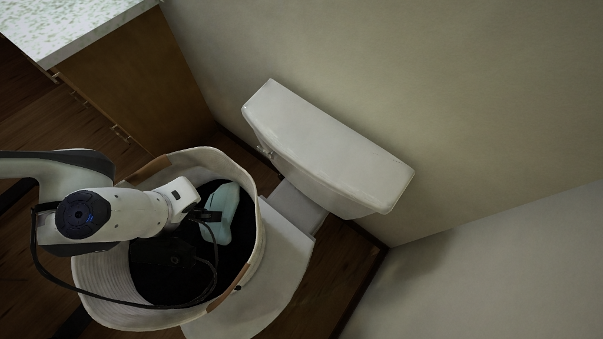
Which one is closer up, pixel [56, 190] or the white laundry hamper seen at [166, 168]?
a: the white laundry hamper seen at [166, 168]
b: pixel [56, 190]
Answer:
b
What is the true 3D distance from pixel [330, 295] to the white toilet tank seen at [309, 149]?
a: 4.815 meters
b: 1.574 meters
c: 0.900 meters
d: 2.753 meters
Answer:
c
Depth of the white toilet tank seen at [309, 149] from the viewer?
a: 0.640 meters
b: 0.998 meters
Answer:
a
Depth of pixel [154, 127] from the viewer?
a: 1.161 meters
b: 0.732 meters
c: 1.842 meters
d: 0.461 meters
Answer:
a
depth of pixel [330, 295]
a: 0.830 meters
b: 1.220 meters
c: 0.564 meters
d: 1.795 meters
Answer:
b
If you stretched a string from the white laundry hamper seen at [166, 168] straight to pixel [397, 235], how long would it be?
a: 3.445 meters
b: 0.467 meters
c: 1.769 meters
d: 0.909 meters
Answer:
d
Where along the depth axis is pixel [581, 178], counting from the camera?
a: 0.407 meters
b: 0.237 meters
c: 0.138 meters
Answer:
a
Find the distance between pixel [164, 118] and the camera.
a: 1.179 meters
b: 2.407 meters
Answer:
a
